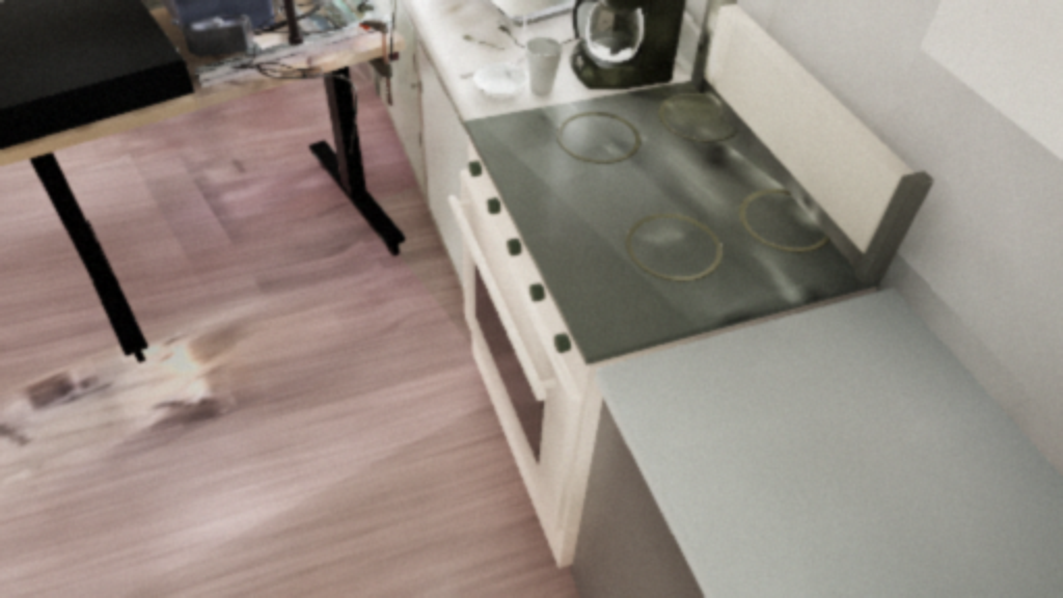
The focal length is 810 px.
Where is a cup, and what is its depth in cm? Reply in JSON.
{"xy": [542, 61], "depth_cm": 192.6}
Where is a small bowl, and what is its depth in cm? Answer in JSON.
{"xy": [503, 77], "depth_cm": 206.0}
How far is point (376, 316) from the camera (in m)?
2.706
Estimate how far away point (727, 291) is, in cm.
158.1
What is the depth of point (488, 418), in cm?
245.1
